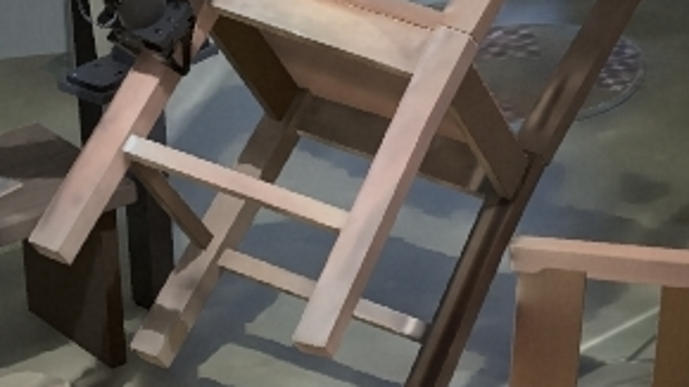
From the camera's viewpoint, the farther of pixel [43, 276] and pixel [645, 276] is pixel [43, 276].
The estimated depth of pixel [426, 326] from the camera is 3.72 m.
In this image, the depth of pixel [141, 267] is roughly 4.07 m.
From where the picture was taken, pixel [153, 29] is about 3.57 m away.
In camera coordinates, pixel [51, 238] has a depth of 3.56 m.
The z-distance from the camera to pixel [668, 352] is 3.45 m.
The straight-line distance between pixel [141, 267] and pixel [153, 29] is 0.58 m.
